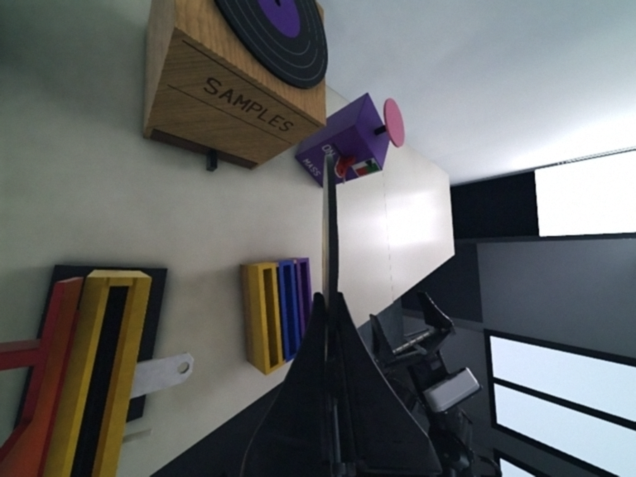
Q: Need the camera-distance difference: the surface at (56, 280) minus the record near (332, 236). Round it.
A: About 4 inches.
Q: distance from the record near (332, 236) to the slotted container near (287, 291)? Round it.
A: Roughly 11 inches.
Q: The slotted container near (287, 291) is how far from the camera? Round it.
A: Looks like 14 inches.
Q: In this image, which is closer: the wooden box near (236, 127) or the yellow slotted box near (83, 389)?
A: Going with the yellow slotted box.
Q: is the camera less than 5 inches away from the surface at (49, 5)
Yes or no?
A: No.
